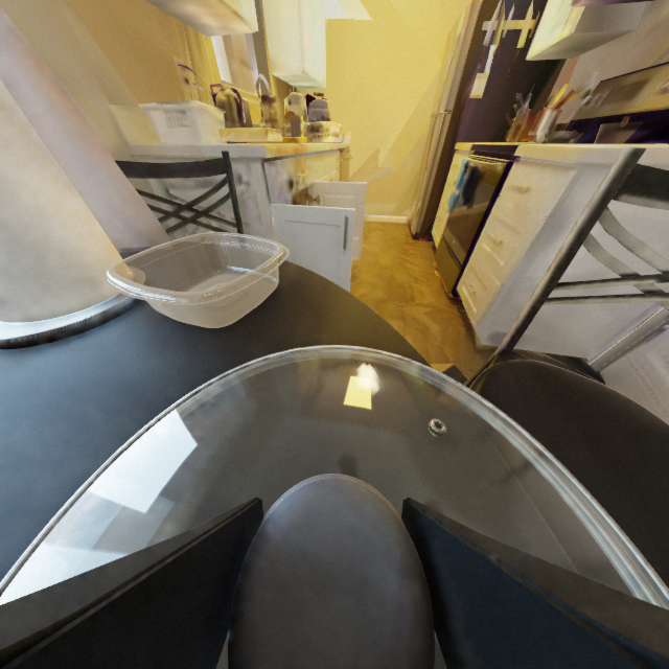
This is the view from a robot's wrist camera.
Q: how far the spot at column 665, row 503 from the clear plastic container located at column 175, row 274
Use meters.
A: 0.85 m
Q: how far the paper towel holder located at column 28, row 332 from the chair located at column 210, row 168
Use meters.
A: 0.87 m
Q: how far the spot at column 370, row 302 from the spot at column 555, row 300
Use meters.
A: 1.12 m
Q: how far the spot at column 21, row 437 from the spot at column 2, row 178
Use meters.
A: 0.21 m
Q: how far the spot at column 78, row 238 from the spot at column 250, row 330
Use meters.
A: 0.20 m
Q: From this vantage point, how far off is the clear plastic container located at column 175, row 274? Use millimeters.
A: 288 mm
